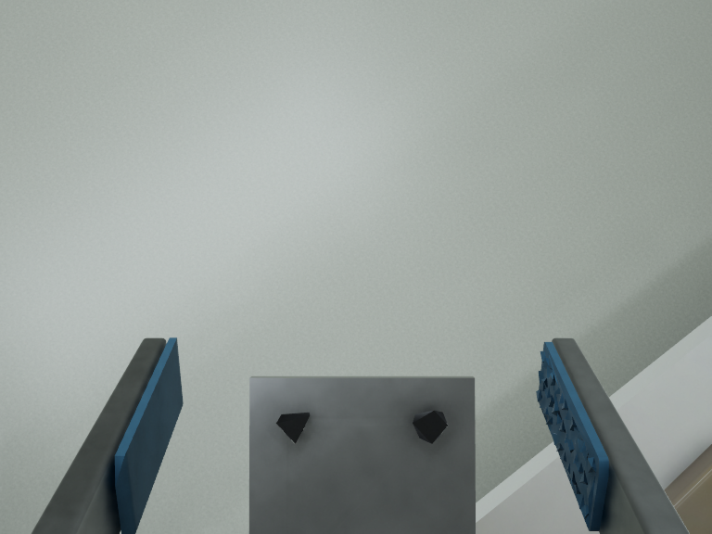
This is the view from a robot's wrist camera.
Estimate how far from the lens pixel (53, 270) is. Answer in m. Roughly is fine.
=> 1.2 metres
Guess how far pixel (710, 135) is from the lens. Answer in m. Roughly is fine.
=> 1.4 metres
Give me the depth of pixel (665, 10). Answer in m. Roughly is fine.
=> 1.4 metres
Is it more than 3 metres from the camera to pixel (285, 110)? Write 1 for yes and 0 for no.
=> 0
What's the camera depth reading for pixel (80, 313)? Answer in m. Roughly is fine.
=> 1.2 metres
